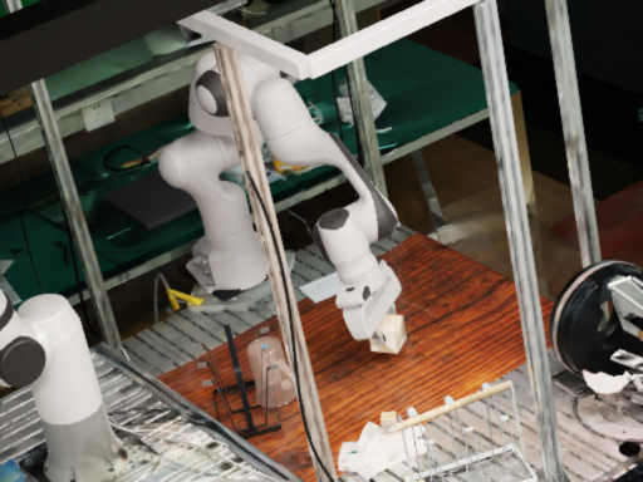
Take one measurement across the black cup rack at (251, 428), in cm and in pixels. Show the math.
Actual size ≈ 24.7 cm
Opposite edges: (228, 325), (256, 435)
Size in pixels = sqrt((256 - 228)^2 + (435 - 325)^2) = 114 px
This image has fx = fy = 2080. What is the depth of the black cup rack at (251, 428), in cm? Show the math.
Depth = focal length * actual size / size in pixels = 2080 * 24.7 / 114 = 450.7 cm
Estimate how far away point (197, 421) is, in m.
4.295
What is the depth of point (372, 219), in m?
4.414
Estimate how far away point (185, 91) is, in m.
5.755
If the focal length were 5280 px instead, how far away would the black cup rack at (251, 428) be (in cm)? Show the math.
Depth = focal length * actual size / size in pixels = 5280 * 24.7 / 114 = 1144.0 cm
